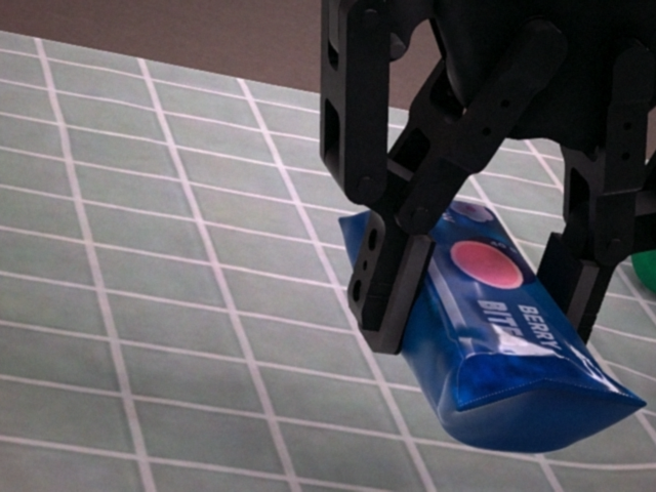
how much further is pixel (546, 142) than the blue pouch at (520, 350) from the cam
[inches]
18.2in
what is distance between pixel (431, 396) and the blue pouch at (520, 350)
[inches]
1.1in
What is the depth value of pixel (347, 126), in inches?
23.3in
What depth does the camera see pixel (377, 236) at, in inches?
24.6in
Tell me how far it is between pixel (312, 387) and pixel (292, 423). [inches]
1.2in
